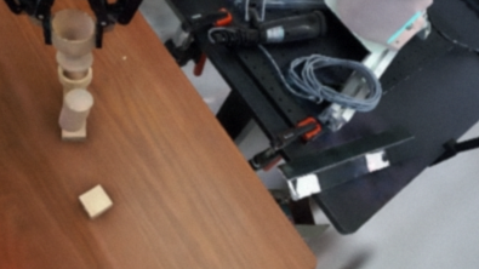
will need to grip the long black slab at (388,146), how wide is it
Around 60 millimetres across.
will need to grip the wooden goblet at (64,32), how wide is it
Around 44 millimetres across.
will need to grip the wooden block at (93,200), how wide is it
Around 30 millimetres across.
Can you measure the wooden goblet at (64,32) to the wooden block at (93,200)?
It comes to 197 millimetres.
